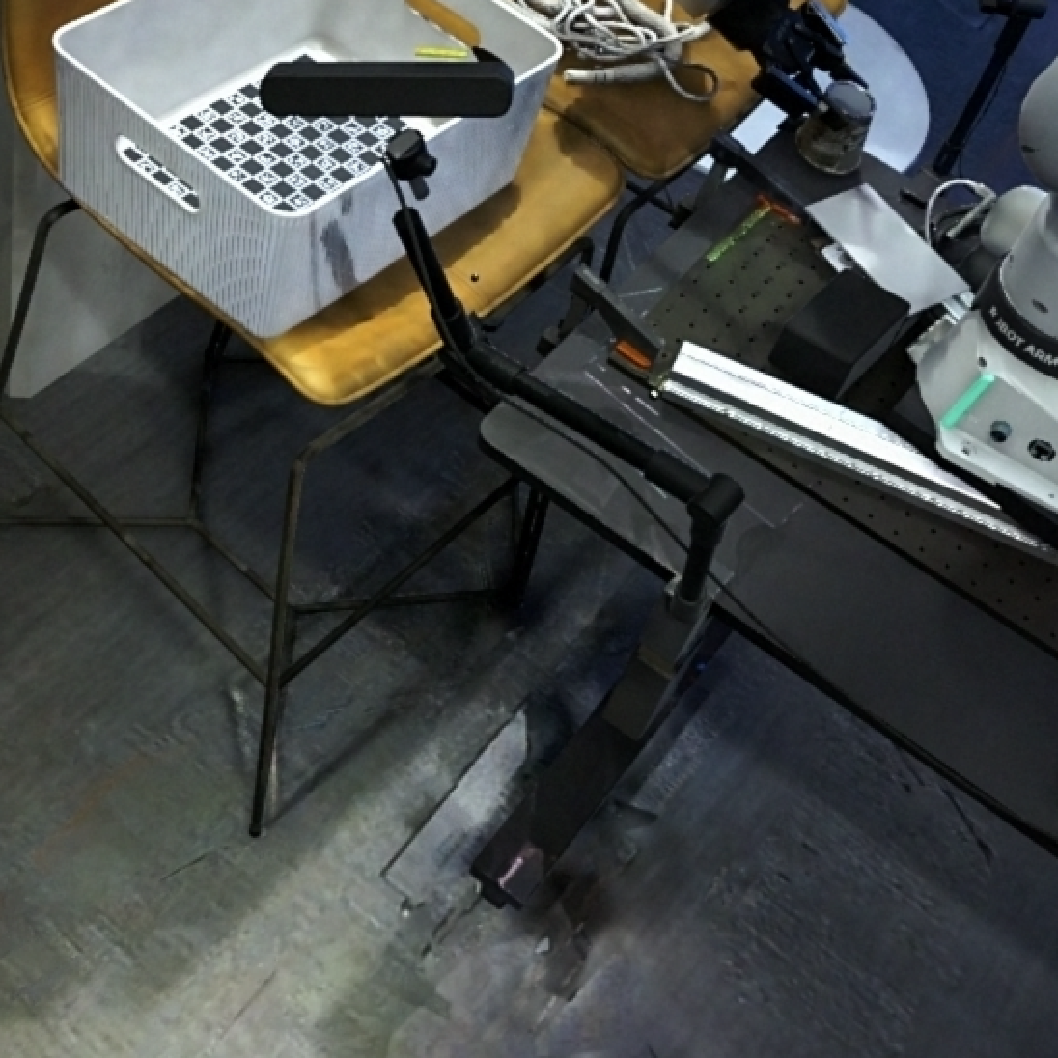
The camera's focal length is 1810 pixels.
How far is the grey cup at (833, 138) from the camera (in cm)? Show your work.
Actual size ~ 8.9 cm
Opposite edges: (815, 165), (866, 90)
Size in pixels = sqrt((866 - 815)**2 + (165 - 90)**2) = 91 px
Distance = focal length * actual size / size in pixels = 1810 * 8.9 / 91 = 177.0 cm
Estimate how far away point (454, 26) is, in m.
1.88
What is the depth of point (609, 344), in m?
1.64
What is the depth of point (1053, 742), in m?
1.45
